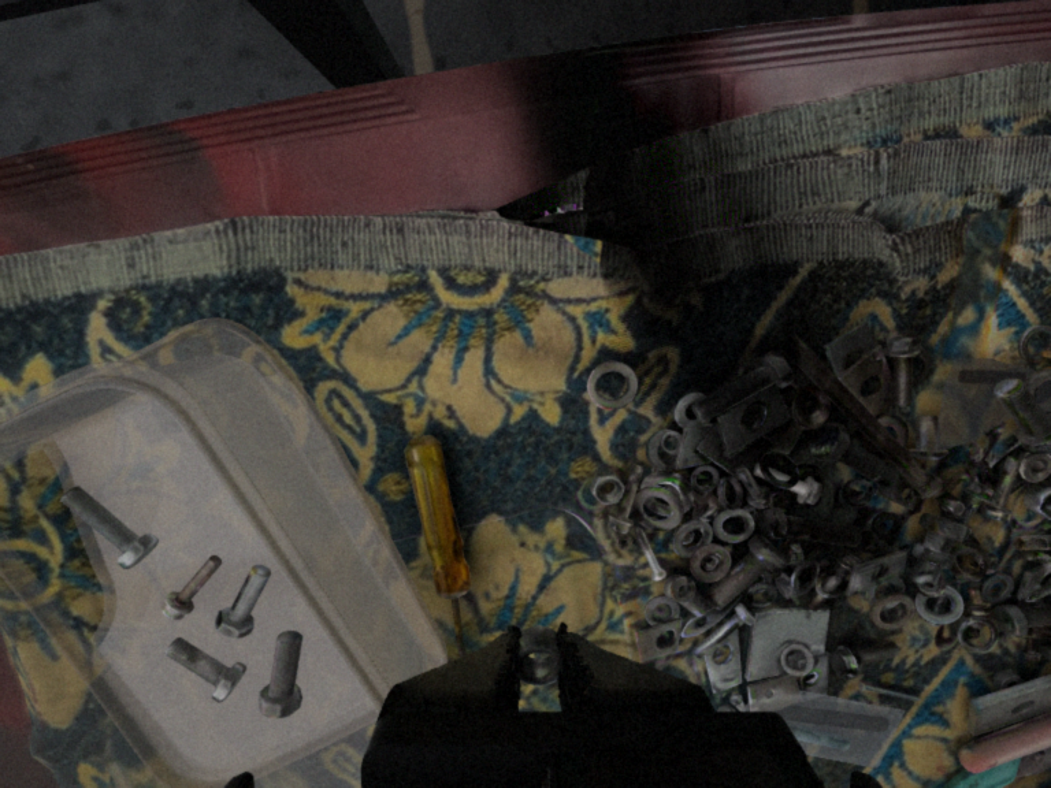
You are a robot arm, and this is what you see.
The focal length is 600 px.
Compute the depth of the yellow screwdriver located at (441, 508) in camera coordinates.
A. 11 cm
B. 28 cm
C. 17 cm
B
